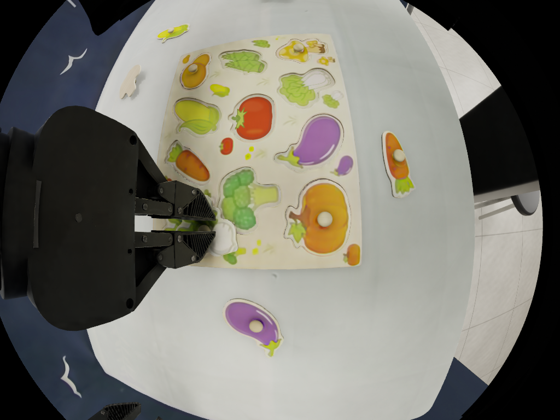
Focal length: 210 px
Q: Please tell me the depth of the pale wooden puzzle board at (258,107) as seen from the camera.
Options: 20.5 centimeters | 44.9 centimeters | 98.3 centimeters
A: 20.5 centimeters
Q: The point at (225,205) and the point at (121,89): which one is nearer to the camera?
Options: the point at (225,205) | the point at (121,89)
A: the point at (225,205)
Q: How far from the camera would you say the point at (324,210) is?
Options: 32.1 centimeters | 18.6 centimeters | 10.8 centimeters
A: 18.6 centimeters
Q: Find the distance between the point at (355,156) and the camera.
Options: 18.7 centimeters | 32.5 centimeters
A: 18.7 centimeters
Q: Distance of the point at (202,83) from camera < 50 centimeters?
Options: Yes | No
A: Yes
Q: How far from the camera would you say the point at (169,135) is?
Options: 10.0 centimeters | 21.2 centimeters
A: 21.2 centimeters
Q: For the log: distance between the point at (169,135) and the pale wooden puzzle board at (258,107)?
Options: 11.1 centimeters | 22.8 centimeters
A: 11.1 centimeters
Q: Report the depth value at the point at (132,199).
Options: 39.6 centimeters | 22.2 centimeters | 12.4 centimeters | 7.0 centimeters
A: 7.0 centimeters
